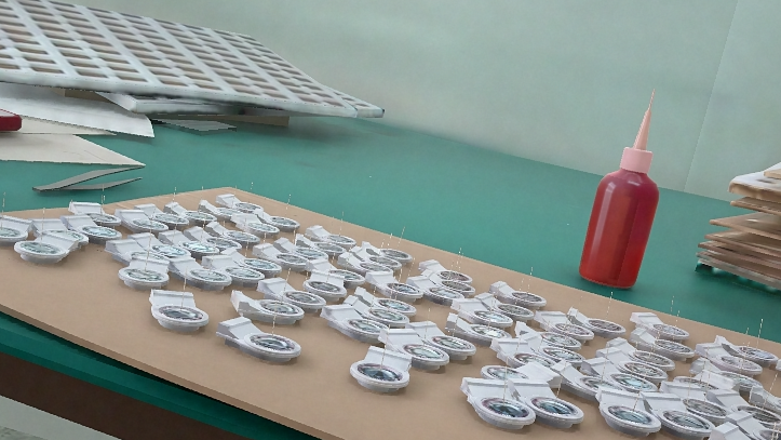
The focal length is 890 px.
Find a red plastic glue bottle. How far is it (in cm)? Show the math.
Location: (623, 200)
Edges: (605, 285), (633, 172)
Span in the image = sqrt((633 - 605)**2 + (285 - 172)**2) = 116 px
True span ~ 7.4 cm
Distance from the camera = focal length * true span / span in the image = 890 * 7.4 / 116 = 56.8 cm
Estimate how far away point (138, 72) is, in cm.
90.2
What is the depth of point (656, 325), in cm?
46.6
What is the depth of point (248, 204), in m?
0.565
